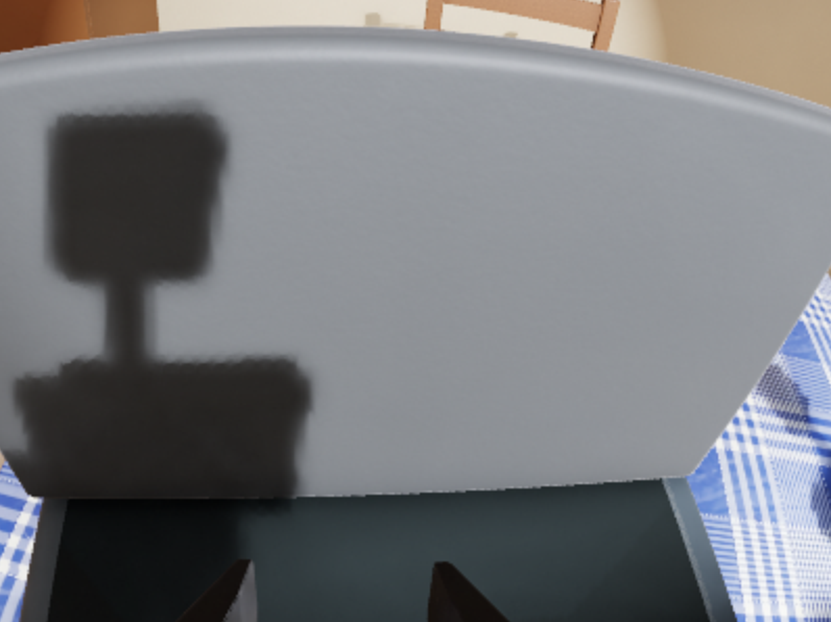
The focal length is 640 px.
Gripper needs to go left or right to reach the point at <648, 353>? right
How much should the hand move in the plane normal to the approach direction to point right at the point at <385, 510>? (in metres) right: 0.018 meters and down: 0.095 meters
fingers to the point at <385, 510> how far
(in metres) about 0.179 meters
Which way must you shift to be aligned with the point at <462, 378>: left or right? right
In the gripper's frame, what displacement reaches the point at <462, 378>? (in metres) right: 0.044 meters, down: 0.016 meters and forward: 0.126 meters
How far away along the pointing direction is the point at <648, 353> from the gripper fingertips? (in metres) about 0.125 meters
